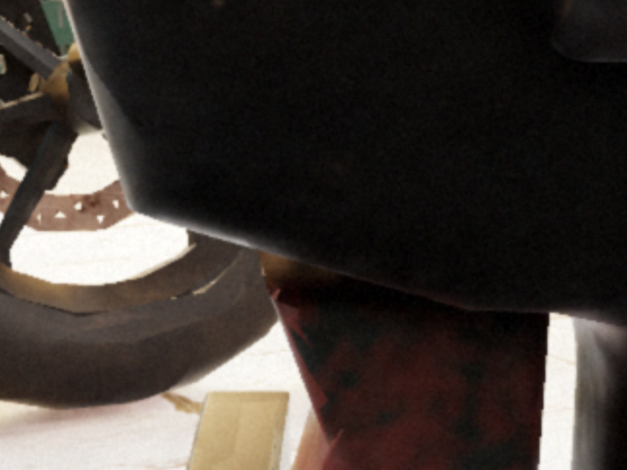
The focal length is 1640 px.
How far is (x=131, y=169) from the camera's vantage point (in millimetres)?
110

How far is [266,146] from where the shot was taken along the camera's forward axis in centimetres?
10.6

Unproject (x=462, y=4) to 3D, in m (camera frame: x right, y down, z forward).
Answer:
(0.010, -0.015, 0.105)

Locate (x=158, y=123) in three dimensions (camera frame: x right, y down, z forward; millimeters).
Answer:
(-10, -7, 107)

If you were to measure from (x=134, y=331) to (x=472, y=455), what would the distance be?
1.051m

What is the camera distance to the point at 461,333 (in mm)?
123

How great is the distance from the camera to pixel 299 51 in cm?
10.5

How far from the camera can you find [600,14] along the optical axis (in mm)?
96

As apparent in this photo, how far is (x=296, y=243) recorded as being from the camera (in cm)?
11.1

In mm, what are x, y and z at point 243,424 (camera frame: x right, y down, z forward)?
(-6, 17, 149)

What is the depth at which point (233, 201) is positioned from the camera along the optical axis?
4.26 inches

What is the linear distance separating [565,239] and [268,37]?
0.080 feet

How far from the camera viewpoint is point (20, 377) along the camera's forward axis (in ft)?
3.702

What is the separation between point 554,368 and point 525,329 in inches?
45.08

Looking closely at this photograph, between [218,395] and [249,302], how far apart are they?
1051 millimetres

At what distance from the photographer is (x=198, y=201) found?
0.356ft
